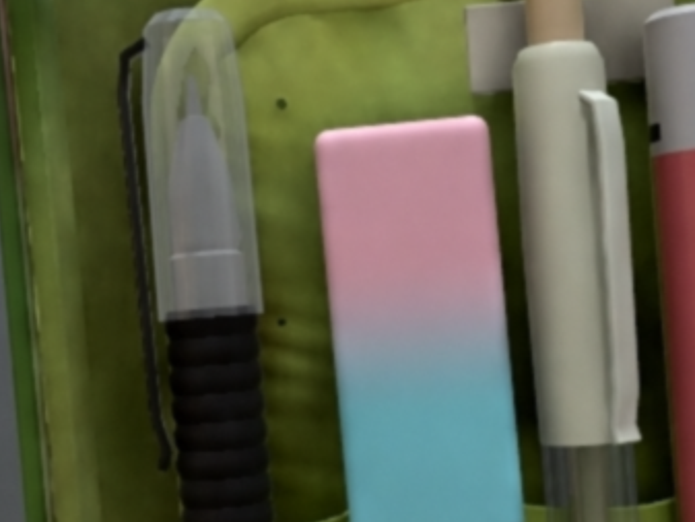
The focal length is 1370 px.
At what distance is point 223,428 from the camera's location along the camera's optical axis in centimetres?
15.3

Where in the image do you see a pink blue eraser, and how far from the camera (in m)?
(388,337), 0.153 m

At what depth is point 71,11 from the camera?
0.574 feet

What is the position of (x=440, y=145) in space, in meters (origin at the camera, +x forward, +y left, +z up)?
(0.153, -0.010, 0.013)

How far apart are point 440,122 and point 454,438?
0.115ft

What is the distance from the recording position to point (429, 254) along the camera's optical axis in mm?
153

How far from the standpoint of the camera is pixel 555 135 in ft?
0.503

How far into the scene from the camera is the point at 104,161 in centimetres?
17.6

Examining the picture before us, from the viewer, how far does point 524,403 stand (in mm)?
163

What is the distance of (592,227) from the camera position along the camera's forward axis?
0.153 m

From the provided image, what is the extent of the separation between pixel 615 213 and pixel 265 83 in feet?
0.148

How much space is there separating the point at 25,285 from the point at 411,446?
0.048m

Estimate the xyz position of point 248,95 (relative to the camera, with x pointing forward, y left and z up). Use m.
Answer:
(0.166, 0.012, 0.020)

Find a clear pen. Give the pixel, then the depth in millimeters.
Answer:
(186, 120), 154 millimeters

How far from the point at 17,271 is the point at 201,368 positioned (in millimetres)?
24

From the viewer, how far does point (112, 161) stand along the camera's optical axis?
17.7cm

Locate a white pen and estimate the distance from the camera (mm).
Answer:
(578, 324), 152 mm
